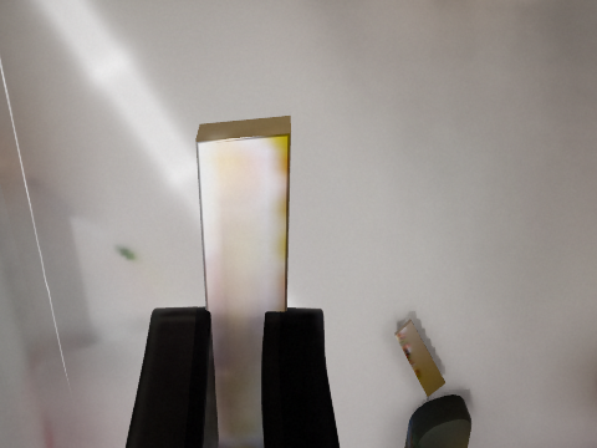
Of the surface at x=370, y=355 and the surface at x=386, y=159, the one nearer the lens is the surface at x=386, y=159.
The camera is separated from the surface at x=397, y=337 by 9.0 inches.
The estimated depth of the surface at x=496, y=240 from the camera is 8.5 inches.
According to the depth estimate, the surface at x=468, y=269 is 8.7 inches from the camera.
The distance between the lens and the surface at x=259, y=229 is 2.6 inches.
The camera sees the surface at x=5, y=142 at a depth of 7.3 inches.
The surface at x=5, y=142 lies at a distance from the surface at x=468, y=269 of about 6.1 inches.
